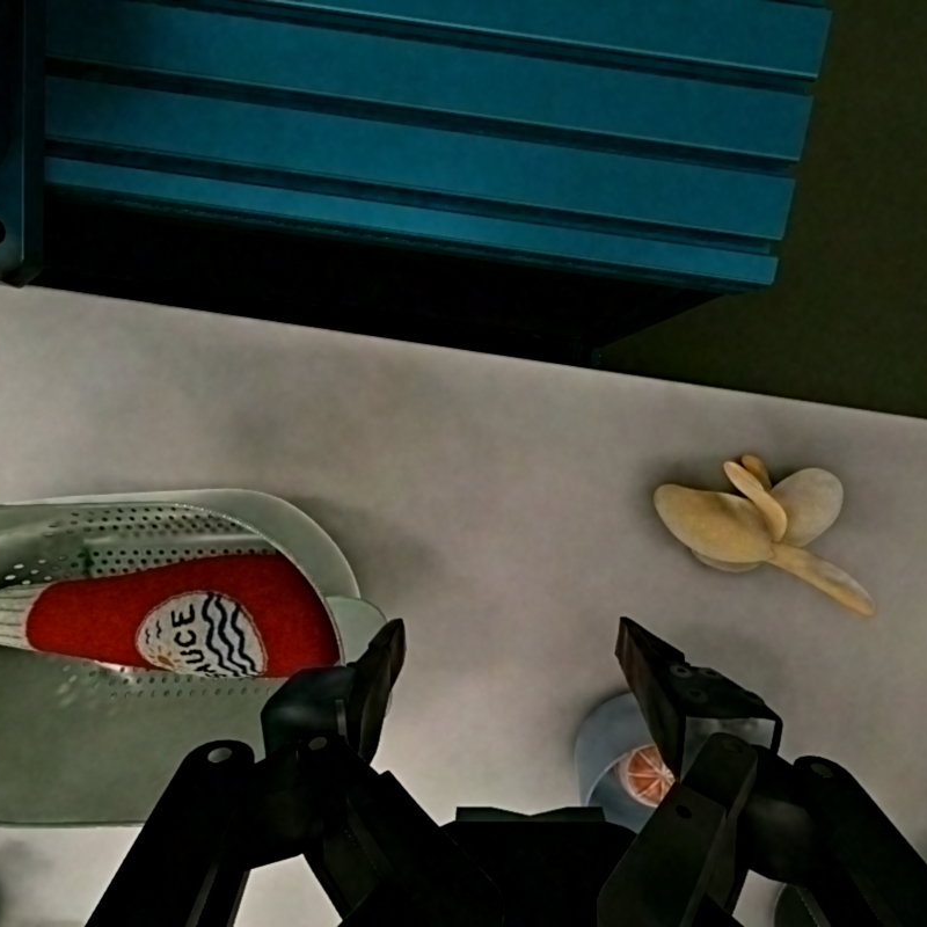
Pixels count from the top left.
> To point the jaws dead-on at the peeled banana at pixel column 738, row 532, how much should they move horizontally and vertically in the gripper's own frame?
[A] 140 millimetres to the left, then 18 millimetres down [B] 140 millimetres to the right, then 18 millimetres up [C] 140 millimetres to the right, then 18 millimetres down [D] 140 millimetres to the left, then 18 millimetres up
B
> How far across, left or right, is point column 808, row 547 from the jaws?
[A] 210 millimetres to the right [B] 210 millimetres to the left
A
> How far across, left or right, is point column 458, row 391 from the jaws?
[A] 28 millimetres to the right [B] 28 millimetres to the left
B
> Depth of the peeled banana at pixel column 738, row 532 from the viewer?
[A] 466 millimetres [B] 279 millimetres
B
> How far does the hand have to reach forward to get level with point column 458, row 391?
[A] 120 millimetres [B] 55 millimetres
A
